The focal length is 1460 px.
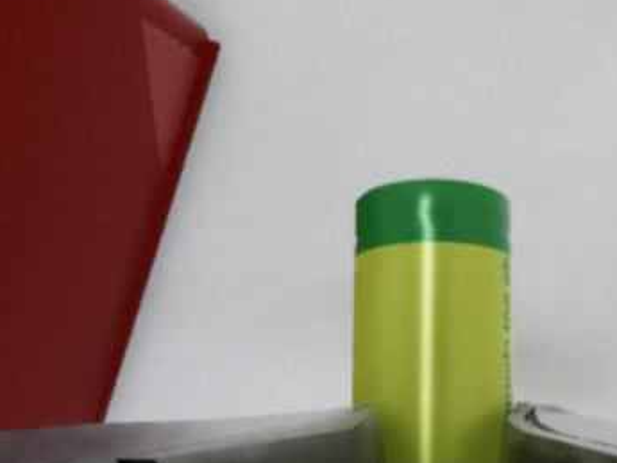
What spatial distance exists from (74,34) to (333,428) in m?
0.206

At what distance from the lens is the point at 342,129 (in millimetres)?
285

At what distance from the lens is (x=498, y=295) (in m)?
0.091

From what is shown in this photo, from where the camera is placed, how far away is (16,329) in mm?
260

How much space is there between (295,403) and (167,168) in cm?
5.5

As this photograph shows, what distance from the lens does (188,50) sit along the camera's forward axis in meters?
0.292

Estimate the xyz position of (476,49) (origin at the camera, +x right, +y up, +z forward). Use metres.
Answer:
(0.032, 0.035, 0.278)

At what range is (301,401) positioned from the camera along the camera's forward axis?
277 millimetres

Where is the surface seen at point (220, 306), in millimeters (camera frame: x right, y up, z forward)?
(-17, -15, 288)

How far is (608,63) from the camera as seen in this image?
0.267m

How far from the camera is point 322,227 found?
28.3 centimetres

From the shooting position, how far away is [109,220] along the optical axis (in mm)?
280

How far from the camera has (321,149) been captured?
28.6 centimetres

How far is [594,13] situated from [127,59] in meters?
0.088

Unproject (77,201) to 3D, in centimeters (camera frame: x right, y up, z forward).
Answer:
(-4.1, 0.6, 26.9)
